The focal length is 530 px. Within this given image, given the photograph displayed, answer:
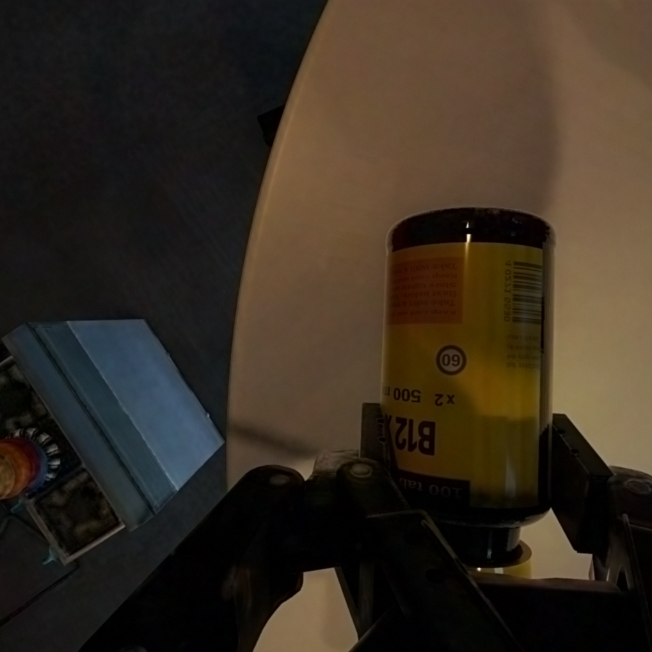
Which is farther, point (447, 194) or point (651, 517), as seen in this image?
point (447, 194)

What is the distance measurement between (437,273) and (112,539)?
1414mm

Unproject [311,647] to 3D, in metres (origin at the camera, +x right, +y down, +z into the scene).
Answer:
(-0.006, 0.136, 0.224)

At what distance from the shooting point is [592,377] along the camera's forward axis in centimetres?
22.0

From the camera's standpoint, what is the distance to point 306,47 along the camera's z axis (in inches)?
49.98

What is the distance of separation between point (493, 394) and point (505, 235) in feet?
0.135

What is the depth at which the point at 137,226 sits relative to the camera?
129.6cm

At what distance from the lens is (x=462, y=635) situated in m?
0.072

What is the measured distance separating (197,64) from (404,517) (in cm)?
140.0

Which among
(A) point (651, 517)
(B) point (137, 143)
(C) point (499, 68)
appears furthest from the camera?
(B) point (137, 143)

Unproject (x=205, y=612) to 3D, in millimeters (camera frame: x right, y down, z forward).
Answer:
(-18, 44, 80)

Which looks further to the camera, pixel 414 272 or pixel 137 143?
pixel 137 143

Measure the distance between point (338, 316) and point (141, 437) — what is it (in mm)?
812

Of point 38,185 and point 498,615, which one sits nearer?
point 498,615

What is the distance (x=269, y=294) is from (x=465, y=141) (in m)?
0.103

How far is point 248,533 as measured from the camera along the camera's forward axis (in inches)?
3.84

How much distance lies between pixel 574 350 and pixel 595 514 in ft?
0.357

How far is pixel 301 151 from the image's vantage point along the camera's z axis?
0.219 meters

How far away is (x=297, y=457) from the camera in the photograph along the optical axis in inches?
8.74

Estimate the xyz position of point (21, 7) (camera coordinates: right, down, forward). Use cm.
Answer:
(-74.9, -78.2, 129.5)

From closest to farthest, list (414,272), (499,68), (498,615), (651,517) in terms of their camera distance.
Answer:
1. (498,615)
2. (651,517)
3. (414,272)
4. (499,68)

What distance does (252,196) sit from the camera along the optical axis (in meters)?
1.283

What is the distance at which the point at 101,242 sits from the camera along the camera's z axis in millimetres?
1300
